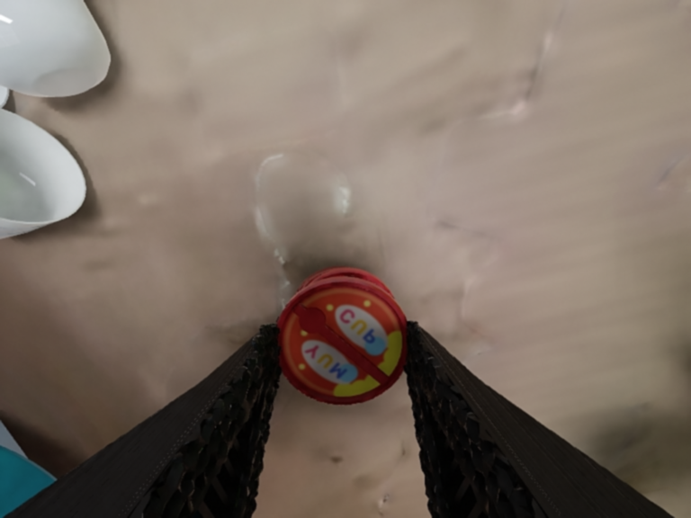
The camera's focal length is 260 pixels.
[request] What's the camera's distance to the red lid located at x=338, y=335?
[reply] approx. 3.7 inches
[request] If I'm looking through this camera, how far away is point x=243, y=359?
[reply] approx. 2.7 inches
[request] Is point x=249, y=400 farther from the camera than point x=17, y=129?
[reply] nope
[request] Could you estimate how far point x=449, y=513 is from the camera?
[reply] approx. 2.5 inches
